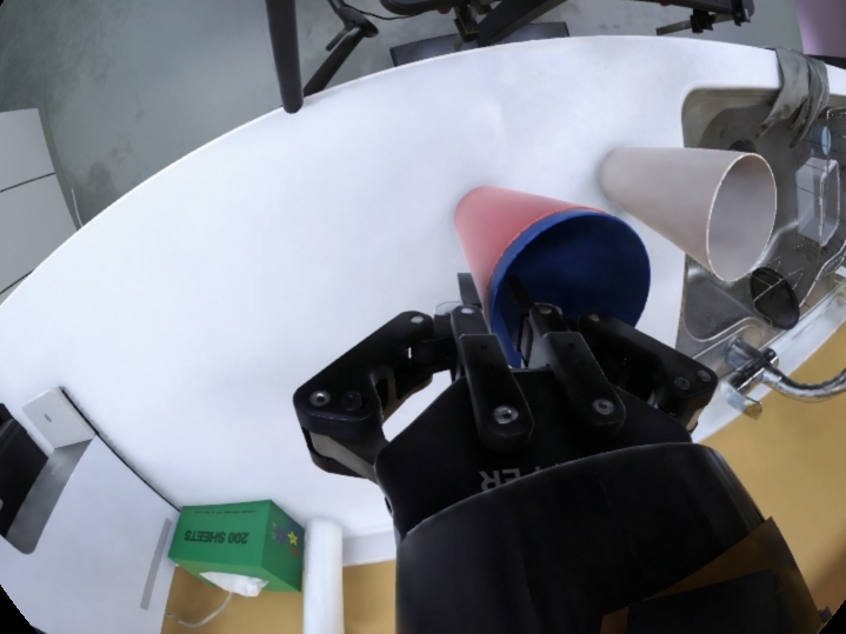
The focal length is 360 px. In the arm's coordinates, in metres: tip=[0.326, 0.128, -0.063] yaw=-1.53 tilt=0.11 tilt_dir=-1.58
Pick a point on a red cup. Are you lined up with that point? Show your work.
Red cup: at (503, 215)
Where the gripper would land: (483, 288)
Error right in the image ≈ 0.015 m
Error up in the image ≈ 0.032 m
Image right, in the arm's axes = (cos(yaw), sin(yaw)) = (cos(-1.53), sin(-1.53)) = (0.041, -0.999)
Image up, in the arm's axes = (-sin(yaw), cos(yaw)) = (0.999, 0.041)
Move = error right × image right + error up × image up = 0.015 × (0.041, -0.999) + 0.032 × (0.999, 0.041) = (0.033, -0.014) m
New position = tip + move = (0.326, 0.128) + (0.033, -0.014) = (0.359, 0.114) m
Distance to move = √(0.033² + (-0.014)²) = 0.036 m
Lined up (within 0.02 m)? 0.036 ≥ 0.02, so no
